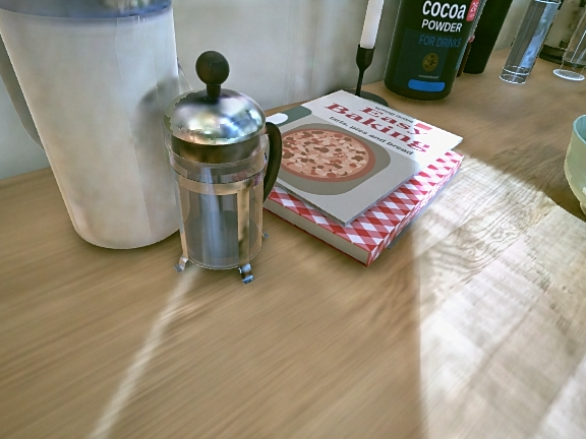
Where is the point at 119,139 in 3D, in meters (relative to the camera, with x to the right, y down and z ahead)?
(-0.130, -0.060, 0.298)

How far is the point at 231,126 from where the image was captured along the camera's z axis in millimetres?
263

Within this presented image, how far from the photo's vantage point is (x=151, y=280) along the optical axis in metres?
0.342

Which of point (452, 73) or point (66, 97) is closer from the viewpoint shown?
point (66, 97)

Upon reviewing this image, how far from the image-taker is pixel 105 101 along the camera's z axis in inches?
10.91

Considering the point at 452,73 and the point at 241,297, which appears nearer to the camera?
the point at 241,297

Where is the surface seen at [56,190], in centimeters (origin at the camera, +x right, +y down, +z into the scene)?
(-25.6, -3.1, 43.1)

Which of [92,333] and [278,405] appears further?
[92,333]

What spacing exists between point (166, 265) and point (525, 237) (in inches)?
14.77

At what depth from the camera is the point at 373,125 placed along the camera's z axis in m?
0.558

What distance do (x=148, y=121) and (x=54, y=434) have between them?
0.217 meters

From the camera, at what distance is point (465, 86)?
800 millimetres

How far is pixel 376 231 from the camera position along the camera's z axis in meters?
0.384

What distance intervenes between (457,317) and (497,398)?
0.071 meters

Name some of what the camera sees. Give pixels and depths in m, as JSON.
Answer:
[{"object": "cookbook", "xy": [327, 145], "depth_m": 0.500}, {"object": "red checkered book", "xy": [378, 221], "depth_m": 0.396}, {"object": "black tub", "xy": [442, 37], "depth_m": 0.642}, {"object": "french press", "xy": [230, 211], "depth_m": 0.303}]

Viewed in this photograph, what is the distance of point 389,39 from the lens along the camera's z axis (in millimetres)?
738

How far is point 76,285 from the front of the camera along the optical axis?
1.091 feet

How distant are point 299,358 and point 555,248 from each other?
12.20 inches
